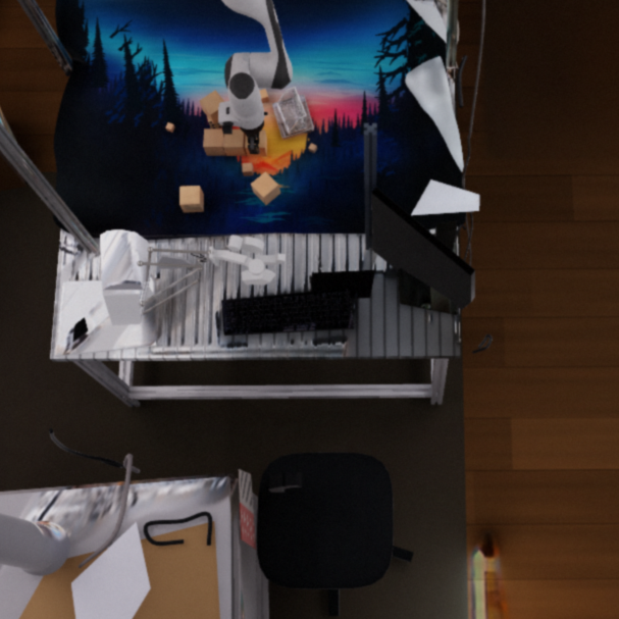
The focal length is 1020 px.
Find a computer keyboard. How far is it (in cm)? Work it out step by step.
Pixel: (321, 314)
Opposite edges: (223, 320), (350, 308)
Span in pixels = sqrt((350 - 223)**2 + (320 - 308)**2) = 128 px
Real span ~ 37.3 cm
Distance from the camera = focal length * real span / span in pixels = 1020 * 37.3 / 128 = 297.2 cm
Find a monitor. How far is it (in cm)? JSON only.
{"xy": [441, 276], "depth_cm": 281.1}
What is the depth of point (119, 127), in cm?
316.0
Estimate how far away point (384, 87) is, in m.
3.190
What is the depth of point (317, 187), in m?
3.106
